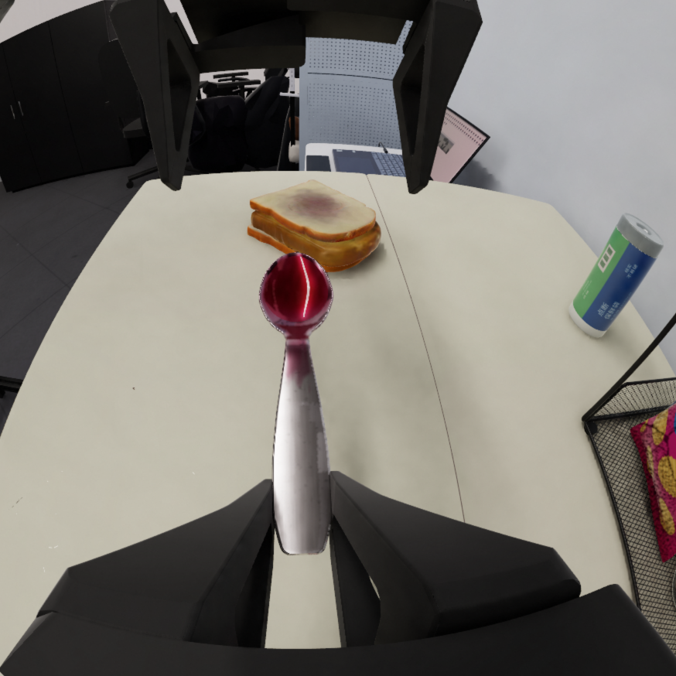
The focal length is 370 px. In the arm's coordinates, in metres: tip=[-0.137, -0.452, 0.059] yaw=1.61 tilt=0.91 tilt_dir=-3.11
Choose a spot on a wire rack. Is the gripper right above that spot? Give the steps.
Wire rack: pixel (593, 428)
Where the gripper would land: (296, 558)
Gap right in the picture: about 0.285 m
Gap up in the picture: about 0.082 m
Picture right, in the arm's axes = (cos(yaw), sin(yaw)) = (cos(1.61), sin(1.61)) = (-0.039, 0.999)
Picture up, in the arm's axes = (-sin(yaw), cos(yaw)) = (-0.999, -0.039)
Move = gap right * picture right + gap up * picture up = 0.285 * (-0.039, 0.999) + 0.082 * (-0.999, -0.039) = (-0.093, 0.282) m
New position = tip + move = (-0.137, -0.452) + (-0.093, 0.282) = (-0.230, -0.170) m
Length of the move = sqrt((-0.093)^2 + 0.282^2) = 0.297 m
Lined up (within 0.02 m)? 0.297 >= 0.02, so no
